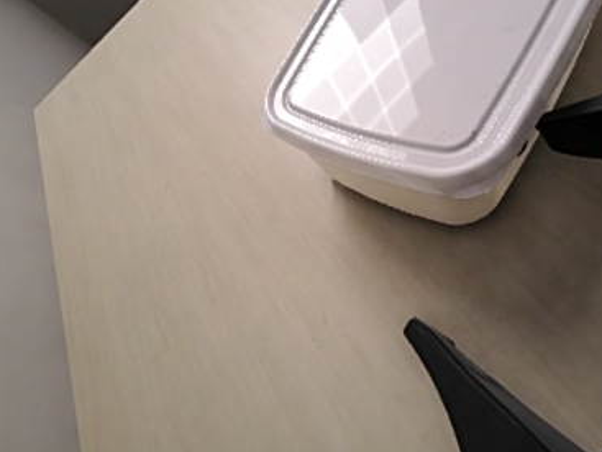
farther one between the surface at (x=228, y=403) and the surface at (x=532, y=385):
surface at (x=228, y=403)
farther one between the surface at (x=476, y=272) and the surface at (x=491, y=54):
surface at (x=476, y=272)
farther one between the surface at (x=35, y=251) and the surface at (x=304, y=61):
surface at (x=35, y=251)
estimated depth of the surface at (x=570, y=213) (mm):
125
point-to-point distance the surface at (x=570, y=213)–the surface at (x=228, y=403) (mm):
215
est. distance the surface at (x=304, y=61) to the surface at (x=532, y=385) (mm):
194
